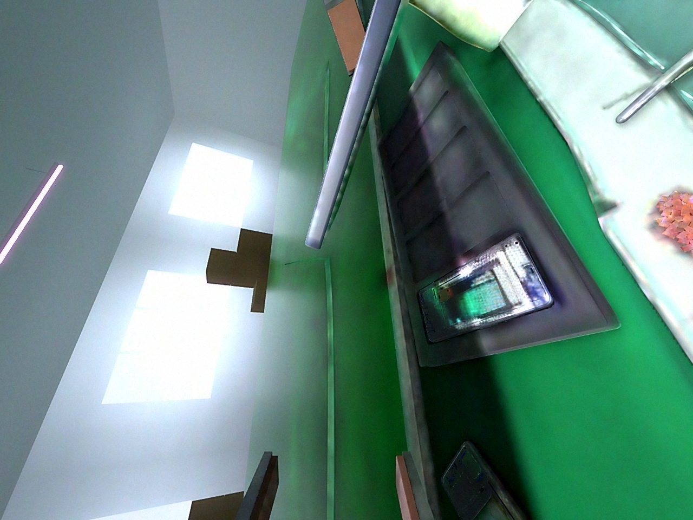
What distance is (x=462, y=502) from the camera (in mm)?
293

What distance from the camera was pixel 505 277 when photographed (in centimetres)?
27.0

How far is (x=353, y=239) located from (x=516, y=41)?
1.565 feet

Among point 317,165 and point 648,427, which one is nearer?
point 648,427

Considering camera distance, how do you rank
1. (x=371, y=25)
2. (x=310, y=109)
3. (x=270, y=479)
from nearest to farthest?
1. (x=371, y=25)
2. (x=270, y=479)
3. (x=310, y=109)

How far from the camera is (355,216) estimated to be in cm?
70.0

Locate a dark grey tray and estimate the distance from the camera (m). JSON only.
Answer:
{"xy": [431, 163], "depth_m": 0.421}

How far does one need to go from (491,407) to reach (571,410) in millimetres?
82

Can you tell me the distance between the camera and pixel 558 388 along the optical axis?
0.23 meters

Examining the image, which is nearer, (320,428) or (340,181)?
(340,181)

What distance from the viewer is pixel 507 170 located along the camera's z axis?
0.950 ft

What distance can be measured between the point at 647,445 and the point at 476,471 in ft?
0.54

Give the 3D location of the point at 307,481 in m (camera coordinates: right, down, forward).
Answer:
(-0.114, 0.642, 0.721)

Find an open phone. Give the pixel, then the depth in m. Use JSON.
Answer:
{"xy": [488, 292], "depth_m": 0.286}

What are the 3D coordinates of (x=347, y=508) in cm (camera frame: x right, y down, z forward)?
(0.3, 50.6, 50.5)

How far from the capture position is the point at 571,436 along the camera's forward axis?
22.1 cm

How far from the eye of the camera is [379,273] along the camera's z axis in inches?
21.08

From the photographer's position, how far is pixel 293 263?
1.39m

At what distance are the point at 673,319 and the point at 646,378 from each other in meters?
0.06
